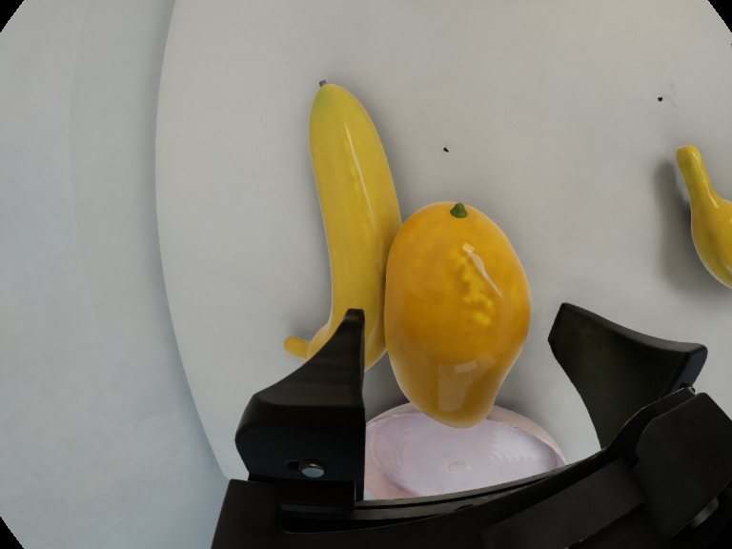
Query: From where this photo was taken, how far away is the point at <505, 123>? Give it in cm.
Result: 11.9
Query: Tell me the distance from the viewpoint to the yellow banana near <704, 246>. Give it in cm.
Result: 7.4
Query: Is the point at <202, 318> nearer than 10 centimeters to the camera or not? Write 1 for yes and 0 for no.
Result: 0
